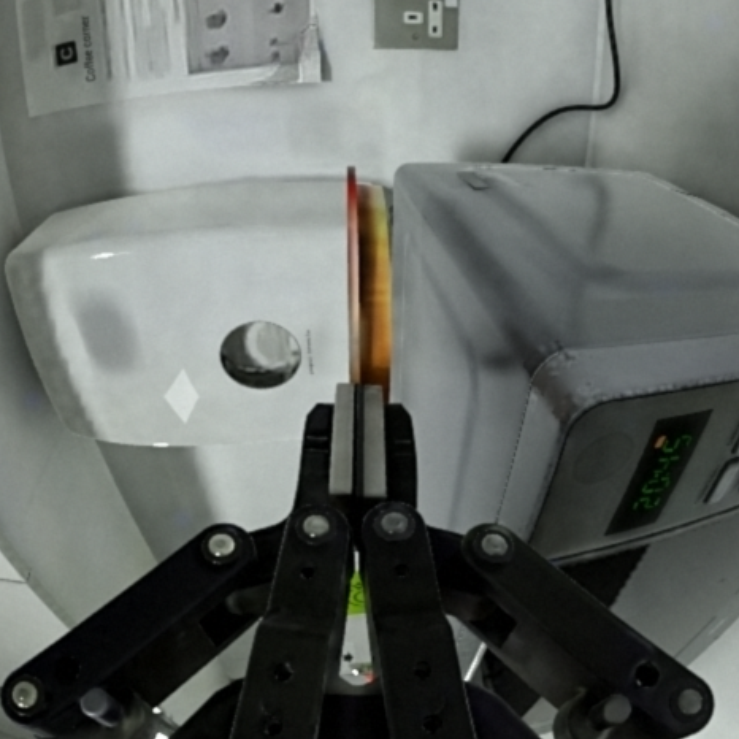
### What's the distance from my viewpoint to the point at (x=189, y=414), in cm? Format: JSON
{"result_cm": 48.1}

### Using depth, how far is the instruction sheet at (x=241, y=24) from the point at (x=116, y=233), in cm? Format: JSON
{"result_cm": 23.0}

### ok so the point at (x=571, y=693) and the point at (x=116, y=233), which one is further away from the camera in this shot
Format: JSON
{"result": "point at (x=116, y=233)"}

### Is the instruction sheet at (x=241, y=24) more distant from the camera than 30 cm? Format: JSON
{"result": true}

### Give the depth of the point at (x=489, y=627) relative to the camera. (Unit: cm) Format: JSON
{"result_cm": 9.5}

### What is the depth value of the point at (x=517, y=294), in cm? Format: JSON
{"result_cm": 17.1}

